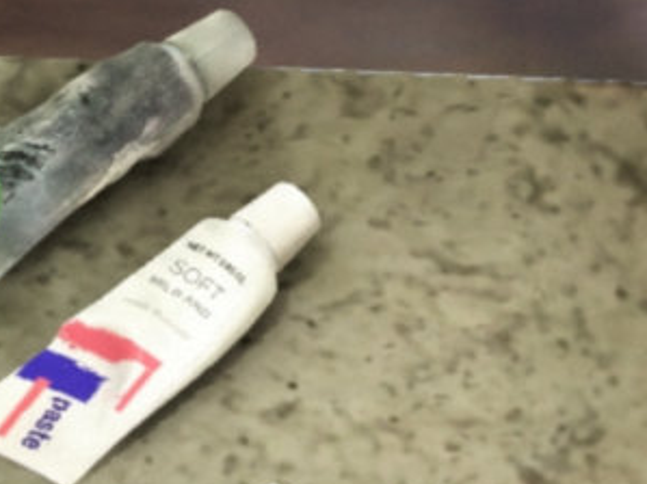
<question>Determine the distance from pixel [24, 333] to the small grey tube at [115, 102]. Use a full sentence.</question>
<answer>Measured point to point, pixel [24, 333] and the small grey tube at [115, 102] are 0.07 m apart.</answer>
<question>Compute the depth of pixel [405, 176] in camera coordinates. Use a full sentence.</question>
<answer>Seen from the camera, pixel [405, 176] lies at a depth of 1.24 m.</answer>
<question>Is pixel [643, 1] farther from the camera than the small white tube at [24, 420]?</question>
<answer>yes</answer>
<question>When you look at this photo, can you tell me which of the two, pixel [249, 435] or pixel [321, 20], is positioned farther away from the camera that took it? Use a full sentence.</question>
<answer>Ranking pixel [249, 435] and pixel [321, 20] by depth, the farther comes out as pixel [321, 20].</answer>
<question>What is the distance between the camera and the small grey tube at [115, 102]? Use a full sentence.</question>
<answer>The range from the camera to the small grey tube at [115, 102] is 1.23 m.</answer>
